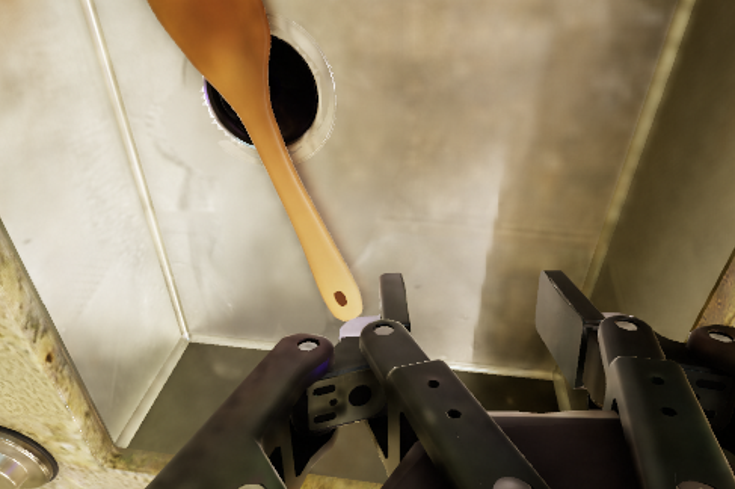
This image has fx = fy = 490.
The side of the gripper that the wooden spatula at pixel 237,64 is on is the left.
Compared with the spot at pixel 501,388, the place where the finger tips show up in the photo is higher.
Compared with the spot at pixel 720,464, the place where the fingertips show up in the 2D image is higher.
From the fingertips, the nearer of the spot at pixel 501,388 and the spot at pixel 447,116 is the spot at pixel 447,116.
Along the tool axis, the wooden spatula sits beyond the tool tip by 21.7 centimetres.
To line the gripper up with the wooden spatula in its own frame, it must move 7.7 centimetres up.
